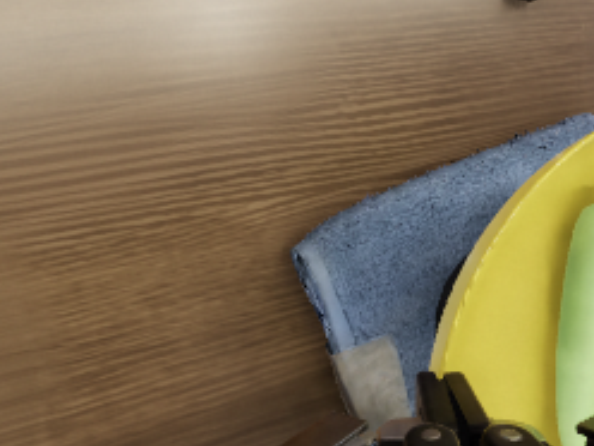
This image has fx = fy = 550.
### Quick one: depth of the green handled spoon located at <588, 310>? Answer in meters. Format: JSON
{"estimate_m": 0.166}

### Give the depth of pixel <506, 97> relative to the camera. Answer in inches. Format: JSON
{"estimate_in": 10.9}

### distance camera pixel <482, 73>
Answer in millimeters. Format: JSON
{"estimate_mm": 273}

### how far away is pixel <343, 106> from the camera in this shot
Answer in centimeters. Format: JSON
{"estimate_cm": 25.8}

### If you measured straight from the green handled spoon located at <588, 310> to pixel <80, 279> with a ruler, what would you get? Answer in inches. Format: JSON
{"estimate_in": 7.7}

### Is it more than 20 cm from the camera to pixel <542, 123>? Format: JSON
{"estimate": true}

